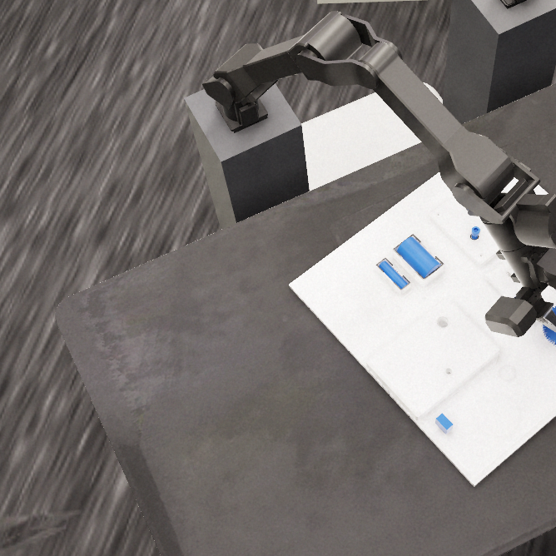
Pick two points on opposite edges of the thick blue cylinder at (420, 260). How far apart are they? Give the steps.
True size ≈ 6.0 cm
Edge pixels: (402, 242), (432, 272)
Apparent size = √((432 − 402)² + (272 − 242)²) = 42 px
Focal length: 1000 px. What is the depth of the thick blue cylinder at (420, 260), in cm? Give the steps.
Distance = focal length × true size ÷ apparent size = 1000 × 6.0 ÷ 42 = 142.9 cm
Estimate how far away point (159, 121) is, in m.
2.487
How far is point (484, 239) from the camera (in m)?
1.429
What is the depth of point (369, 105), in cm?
220.3
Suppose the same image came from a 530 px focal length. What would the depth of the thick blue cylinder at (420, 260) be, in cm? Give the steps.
Distance = focal length × true size ÷ apparent size = 530 × 6.0 ÷ 42 = 75.7 cm
